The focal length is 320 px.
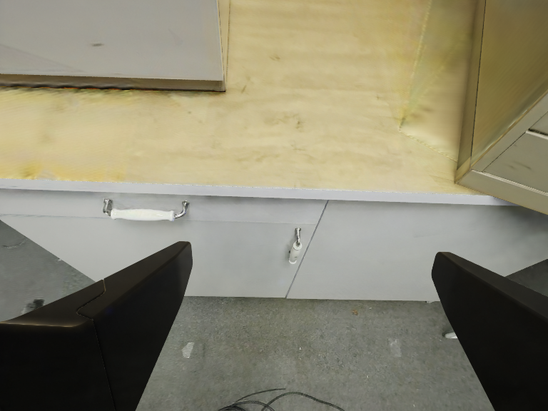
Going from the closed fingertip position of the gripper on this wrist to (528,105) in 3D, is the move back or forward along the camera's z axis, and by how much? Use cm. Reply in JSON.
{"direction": "forward", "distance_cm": 25.0}

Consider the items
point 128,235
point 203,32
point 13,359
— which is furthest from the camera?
point 128,235

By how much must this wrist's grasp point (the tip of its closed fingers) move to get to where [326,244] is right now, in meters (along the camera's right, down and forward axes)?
(0.104, 0.067, 0.599)

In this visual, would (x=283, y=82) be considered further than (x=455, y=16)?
No

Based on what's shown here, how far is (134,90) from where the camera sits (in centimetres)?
54.1

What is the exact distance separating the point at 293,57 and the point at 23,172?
1.584 ft

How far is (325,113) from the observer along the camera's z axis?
545mm

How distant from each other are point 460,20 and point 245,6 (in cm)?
47.6

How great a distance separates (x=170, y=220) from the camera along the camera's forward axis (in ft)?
1.72

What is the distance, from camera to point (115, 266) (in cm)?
85.7

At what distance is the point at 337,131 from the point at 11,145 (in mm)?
495

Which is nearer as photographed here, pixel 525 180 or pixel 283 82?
pixel 525 180

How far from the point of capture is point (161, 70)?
48.1cm

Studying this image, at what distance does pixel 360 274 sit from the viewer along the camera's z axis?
910 millimetres

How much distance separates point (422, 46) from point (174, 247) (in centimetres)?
72.7

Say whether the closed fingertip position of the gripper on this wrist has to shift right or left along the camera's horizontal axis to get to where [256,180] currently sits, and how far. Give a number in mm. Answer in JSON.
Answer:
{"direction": "left", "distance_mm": 39}

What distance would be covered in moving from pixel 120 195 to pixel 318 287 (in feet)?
2.30

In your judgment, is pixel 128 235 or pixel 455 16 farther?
pixel 455 16

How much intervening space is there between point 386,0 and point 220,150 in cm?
56.6

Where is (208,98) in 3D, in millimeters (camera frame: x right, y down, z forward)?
(-111, -183, 544)

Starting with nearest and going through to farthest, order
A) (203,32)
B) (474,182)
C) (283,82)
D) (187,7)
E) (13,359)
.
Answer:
(13,359), (187,7), (203,32), (474,182), (283,82)

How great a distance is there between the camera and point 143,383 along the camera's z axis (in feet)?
0.28

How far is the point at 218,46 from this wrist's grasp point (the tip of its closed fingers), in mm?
424

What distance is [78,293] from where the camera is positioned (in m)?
0.07

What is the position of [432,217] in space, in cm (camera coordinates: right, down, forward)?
(29.6, 2.3, 60.0)

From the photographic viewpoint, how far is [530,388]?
0.239 ft

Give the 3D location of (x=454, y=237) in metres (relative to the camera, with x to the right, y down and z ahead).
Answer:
(0.384, 0.069, 0.682)
